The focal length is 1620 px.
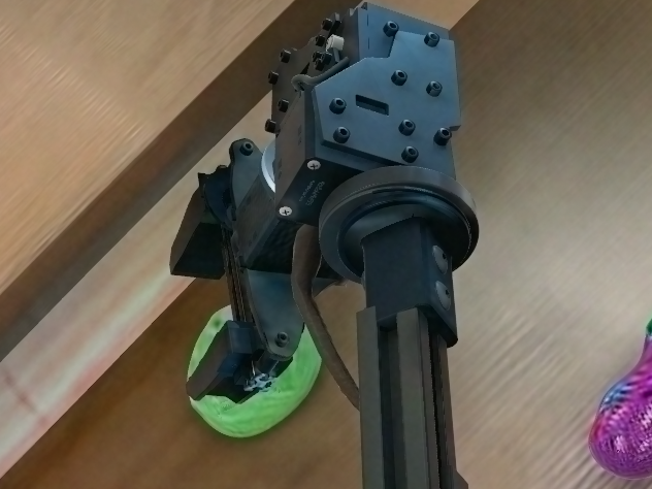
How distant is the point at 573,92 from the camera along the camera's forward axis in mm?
691

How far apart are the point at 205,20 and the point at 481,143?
0.142m

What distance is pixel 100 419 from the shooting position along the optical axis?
2.400 feet

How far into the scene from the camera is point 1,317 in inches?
24.38

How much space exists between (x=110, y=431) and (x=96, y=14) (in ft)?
0.620

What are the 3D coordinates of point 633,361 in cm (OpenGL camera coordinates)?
(11.8, -4.5, -62.1)

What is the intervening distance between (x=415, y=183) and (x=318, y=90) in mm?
45

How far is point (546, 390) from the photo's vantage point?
63.3cm

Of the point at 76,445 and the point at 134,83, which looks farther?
the point at 76,445

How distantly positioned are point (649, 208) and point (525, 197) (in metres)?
0.055

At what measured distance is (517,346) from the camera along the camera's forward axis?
648 mm

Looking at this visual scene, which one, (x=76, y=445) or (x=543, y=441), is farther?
(x=76, y=445)

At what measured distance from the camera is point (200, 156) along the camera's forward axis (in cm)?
63.0

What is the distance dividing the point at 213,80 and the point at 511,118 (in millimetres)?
151

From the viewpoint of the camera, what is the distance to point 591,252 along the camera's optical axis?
652 mm

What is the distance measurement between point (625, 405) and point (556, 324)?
76 mm

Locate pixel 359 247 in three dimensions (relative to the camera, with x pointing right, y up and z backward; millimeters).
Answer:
(10, -1, -491)

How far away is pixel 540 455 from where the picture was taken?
62.2 centimetres

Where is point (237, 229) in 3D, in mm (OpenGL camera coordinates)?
(-34, 6, -622)

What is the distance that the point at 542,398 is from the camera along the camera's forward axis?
63.2 centimetres
